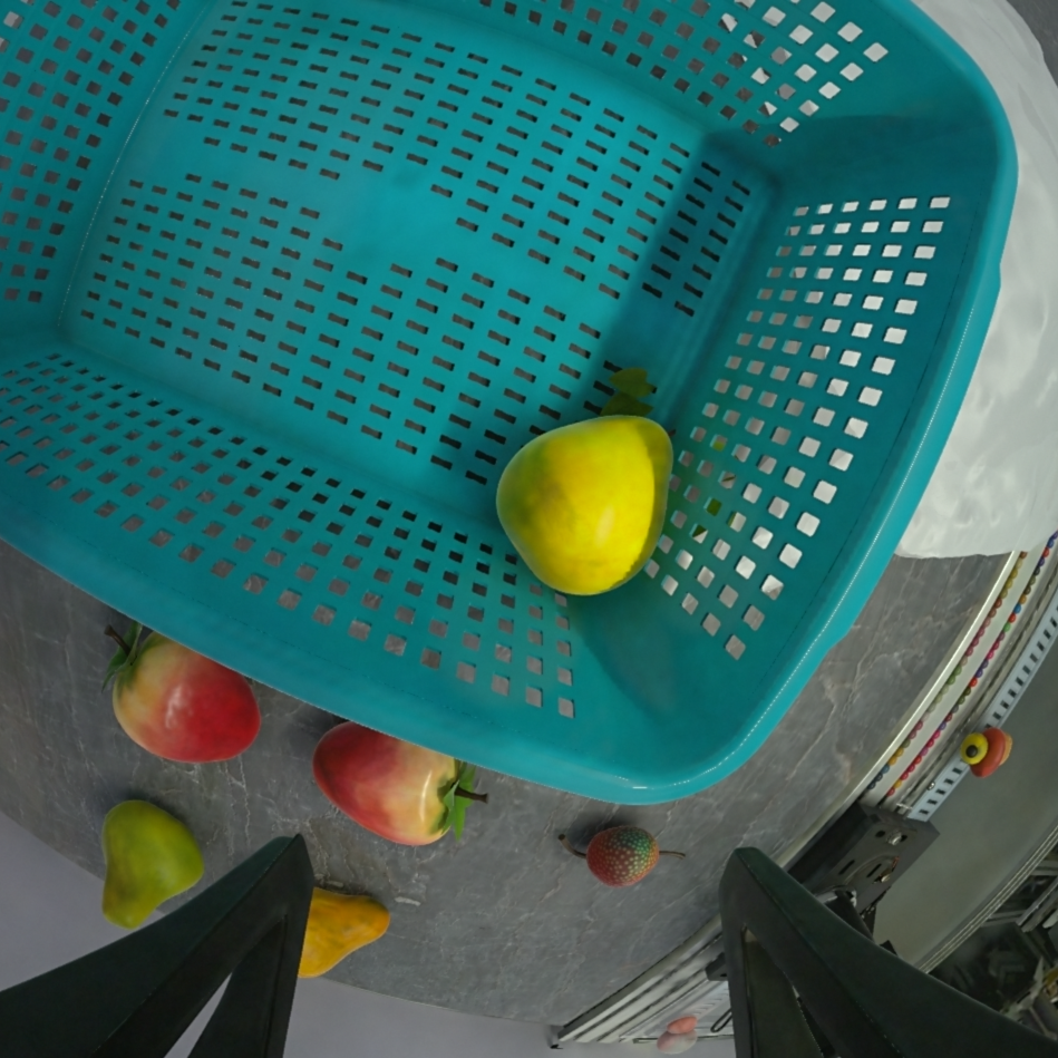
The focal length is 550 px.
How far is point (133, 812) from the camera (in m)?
0.25
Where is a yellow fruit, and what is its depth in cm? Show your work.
Location: (592, 535)
Edge pixels: (555, 429), (653, 550)
Span in pixels = √((653 - 555)² + (550 - 429)²) = 156 px
Actual span ≈ 5.2 cm
Depth = focal length × actual span / span in pixels = 550 × 5.2 / 156 = 18.3 cm
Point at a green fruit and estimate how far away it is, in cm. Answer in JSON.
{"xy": [143, 865], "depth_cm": 22.8}
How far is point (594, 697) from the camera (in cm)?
16.4
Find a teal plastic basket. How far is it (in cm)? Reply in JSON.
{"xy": [889, 135], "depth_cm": 12.5}
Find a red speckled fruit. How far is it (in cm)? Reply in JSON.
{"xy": [620, 845], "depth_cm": 25.8}
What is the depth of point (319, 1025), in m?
0.33
